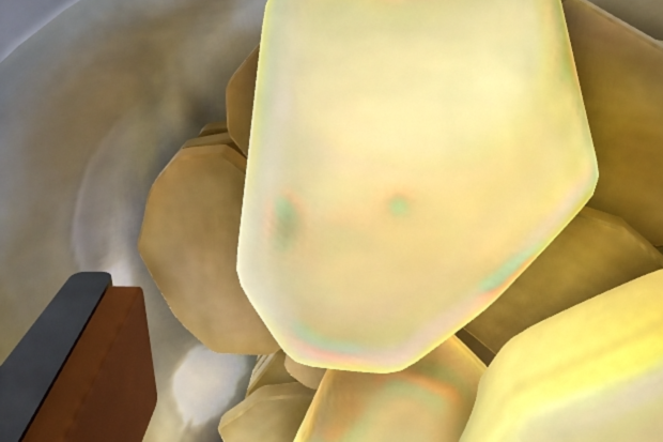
Hey, is the peeled ginger chunk at pixel 355,143 within 0.08 m of your fingertips right now?
yes

What's the approach distance from the fingertips to point 500,298? Reply in plain English.
0.053 m in the pointing direction.

Determine whether point 31,64 is positioned to the right of the gripper in the frame.
no

relative position of point 489,174 wrt fingertips in gripper coords
Reply in plain English.
Go 0.006 m right, 0.003 m up and 0.032 m forward.

For alignment with point 500,298, would you move the gripper left or right? Reply in plain English.
Right.

Going 0.0097 m along the direction the fingers point: short of point 31,64 still?
yes

